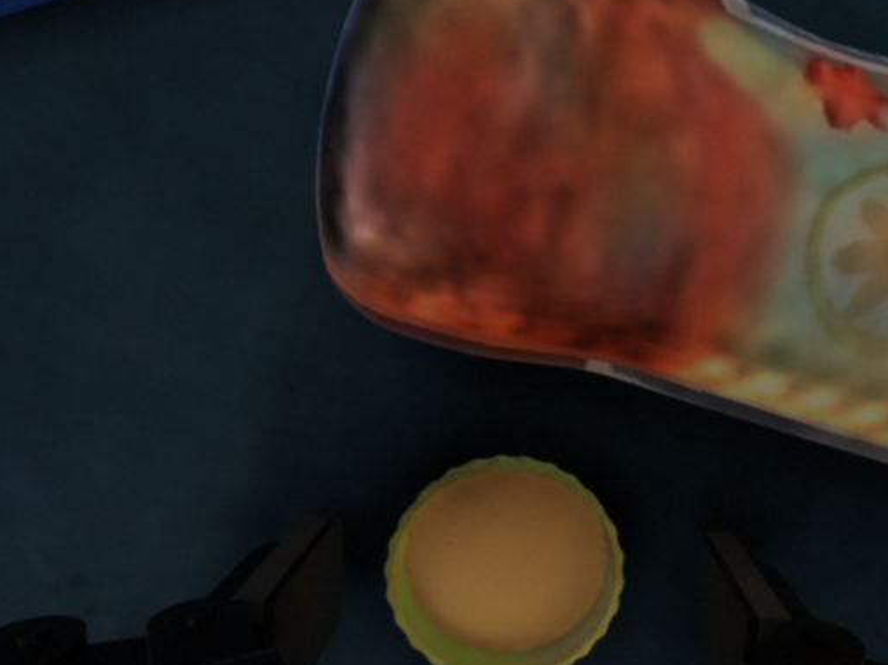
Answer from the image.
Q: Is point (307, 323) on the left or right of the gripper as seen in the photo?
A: Left.
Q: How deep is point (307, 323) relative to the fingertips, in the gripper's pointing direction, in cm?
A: ~1.0 cm.
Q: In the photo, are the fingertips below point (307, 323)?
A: Yes.
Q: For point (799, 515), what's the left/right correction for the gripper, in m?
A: Right 0.061 m.
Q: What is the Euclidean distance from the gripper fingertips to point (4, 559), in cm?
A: ~10.9 cm.
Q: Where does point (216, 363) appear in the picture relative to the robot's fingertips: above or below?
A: Above.
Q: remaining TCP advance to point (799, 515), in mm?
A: ~11 mm.
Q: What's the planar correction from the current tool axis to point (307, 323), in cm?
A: Left 4.2 cm, up 4.9 cm.
